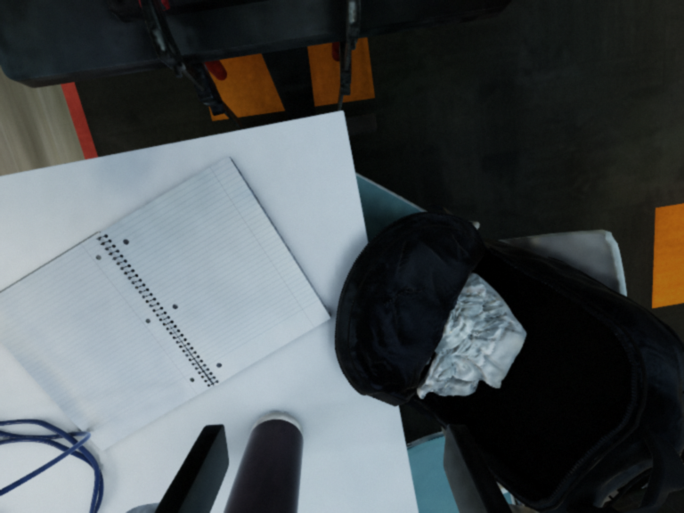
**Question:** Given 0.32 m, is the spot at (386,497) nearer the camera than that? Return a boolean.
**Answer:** False

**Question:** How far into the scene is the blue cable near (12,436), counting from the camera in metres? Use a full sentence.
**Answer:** The distance from the camera to the blue cable near (12,436) is 0.391 m.

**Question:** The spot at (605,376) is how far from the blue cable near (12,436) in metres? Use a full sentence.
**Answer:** Going straight from the blue cable near (12,436) to the spot at (605,376) covers 0.817 m.

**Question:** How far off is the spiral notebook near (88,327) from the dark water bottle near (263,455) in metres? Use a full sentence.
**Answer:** The dark water bottle near (263,455) and the spiral notebook near (88,327) sit about 0.305 m from each other.

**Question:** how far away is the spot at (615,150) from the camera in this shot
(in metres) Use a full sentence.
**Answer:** From the look of it, the spot at (615,150) is 1.121 m from the camera.

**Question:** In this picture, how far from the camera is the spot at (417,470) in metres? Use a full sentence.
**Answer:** The spot at (417,470) sits 0.784 m from the camera.

